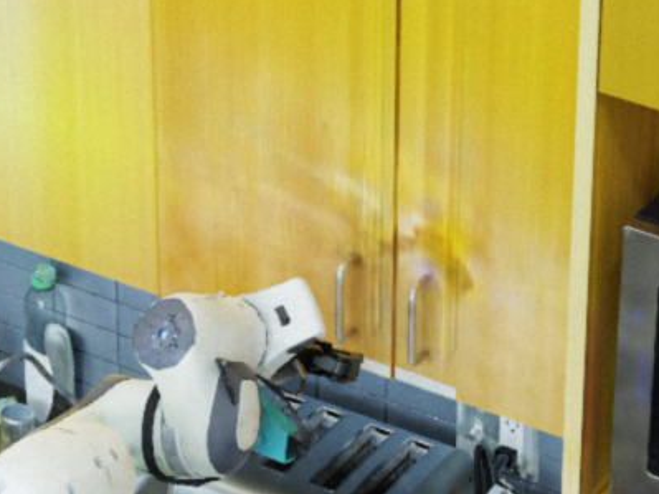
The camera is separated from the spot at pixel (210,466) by 3.57 meters.
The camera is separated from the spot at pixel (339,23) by 3.79 meters.
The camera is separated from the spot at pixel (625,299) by 3.51 meters.
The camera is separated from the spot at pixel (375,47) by 3.78 meters.
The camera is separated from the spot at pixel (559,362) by 3.85 meters.
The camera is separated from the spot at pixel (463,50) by 3.72 meters.
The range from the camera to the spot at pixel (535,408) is 3.90 meters.
